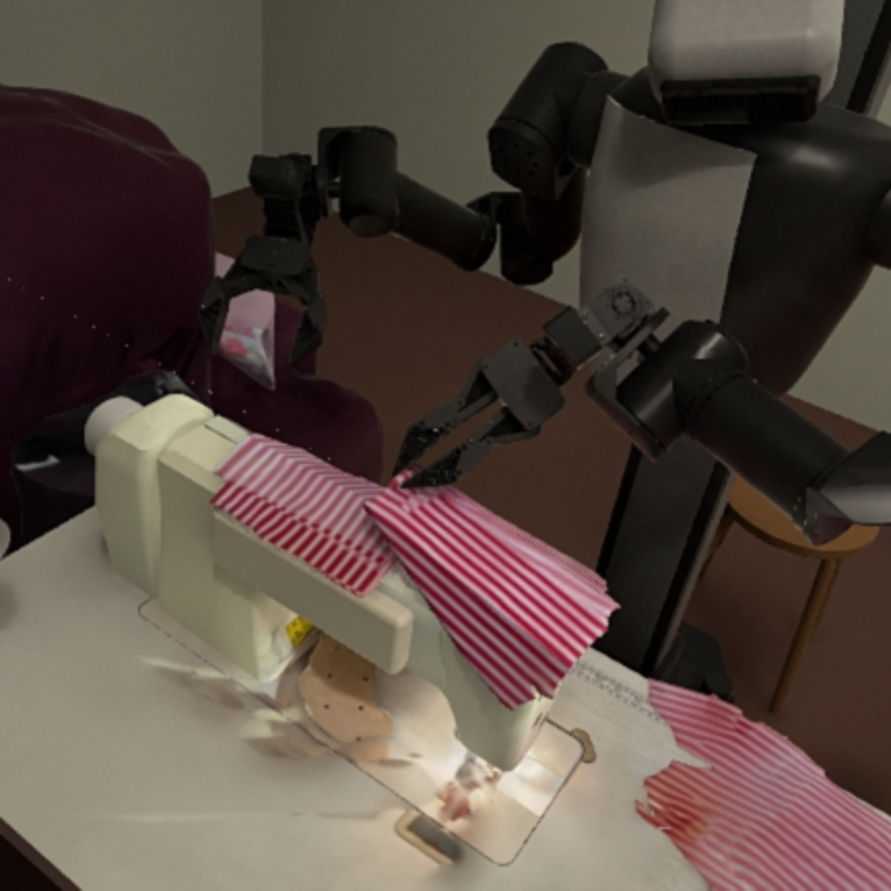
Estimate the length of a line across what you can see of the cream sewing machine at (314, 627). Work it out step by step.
Actual size ≈ 60.9 cm
Endpoints: (99, 441), (538, 820)
Size in the image = √((538 - 99)² + (820 - 441)²) = 580 px
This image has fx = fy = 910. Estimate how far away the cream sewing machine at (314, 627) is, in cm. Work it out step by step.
Depth = focal length × actual size / size in the image = 910 × 60.9 / 580 = 95.5 cm
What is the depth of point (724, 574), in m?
2.363
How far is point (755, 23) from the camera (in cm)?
73.3
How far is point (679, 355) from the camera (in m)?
0.826
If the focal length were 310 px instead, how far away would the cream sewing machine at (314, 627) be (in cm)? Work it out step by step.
Depth = focal length × actual size / size in the image = 310 × 60.9 / 580 = 32.5 cm
